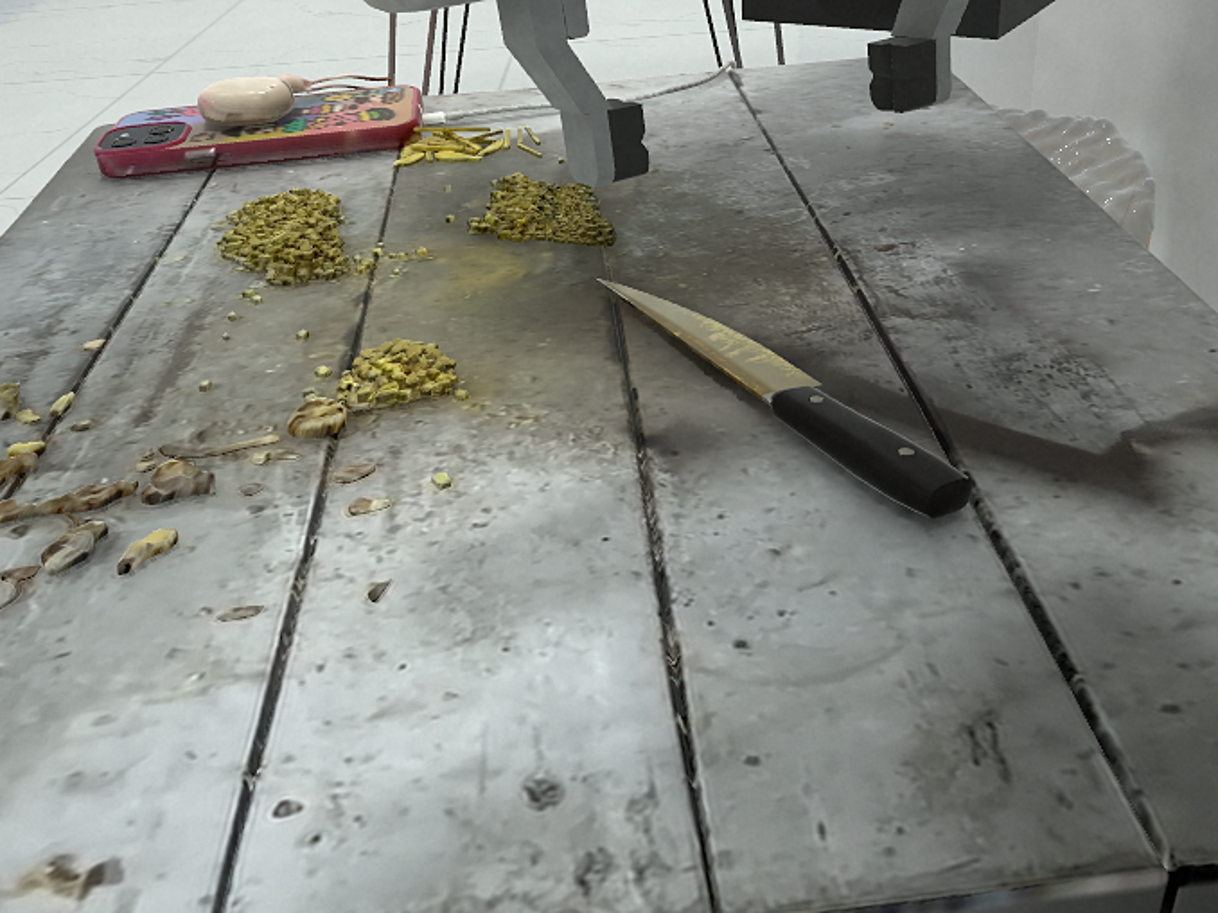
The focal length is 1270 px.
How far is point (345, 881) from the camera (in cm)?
24.3
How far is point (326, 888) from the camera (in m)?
0.24
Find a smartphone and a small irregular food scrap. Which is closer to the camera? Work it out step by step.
Smartphone: at (311, 123), depth ≈ 63.3 cm
Small irregular food scrap: at (85, 541), depth ≈ 34.1 cm
Comparison: 34.1 < 63.3
Answer: small irregular food scrap
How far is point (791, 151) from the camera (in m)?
0.59
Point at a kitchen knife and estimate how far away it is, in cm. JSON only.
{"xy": [769, 376], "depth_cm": 39.2}
